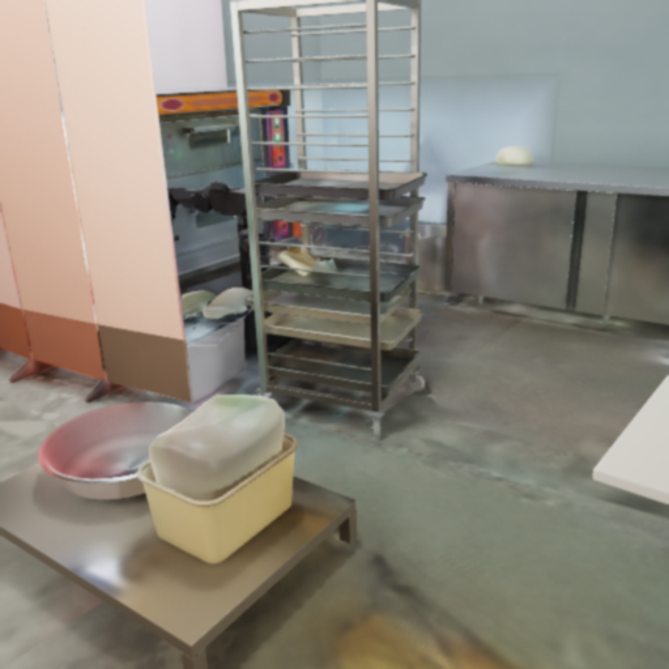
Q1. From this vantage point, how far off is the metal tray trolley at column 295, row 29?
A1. around 2.33 m

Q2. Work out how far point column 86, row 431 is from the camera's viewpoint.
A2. around 2.36 m

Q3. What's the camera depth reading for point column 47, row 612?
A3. around 1.86 m

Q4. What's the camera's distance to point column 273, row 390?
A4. around 2.84 m

